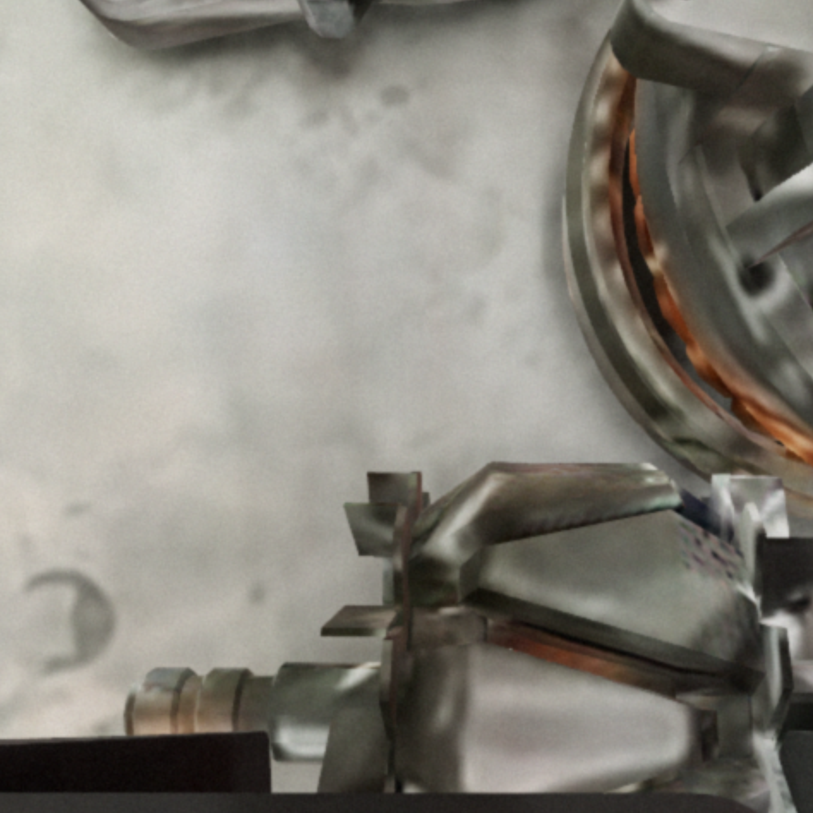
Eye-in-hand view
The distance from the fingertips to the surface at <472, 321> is 11 cm.
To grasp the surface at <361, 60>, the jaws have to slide left.
